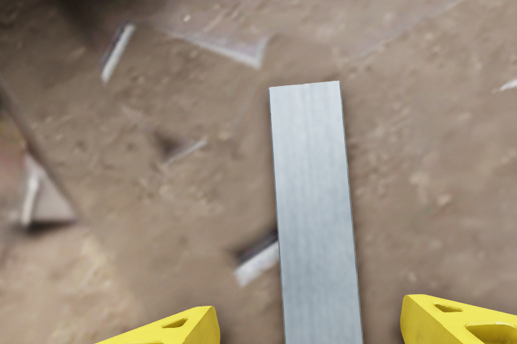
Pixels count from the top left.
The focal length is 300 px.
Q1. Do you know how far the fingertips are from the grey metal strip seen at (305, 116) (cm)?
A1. 6.3 centimetres

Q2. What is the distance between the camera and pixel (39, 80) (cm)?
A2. 11.0 centimetres

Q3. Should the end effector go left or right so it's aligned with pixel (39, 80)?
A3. left

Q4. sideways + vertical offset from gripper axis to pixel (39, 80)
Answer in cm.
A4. left by 9.6 centimetres, up by 6.3 centimetres

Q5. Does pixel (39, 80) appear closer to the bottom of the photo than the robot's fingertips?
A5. no

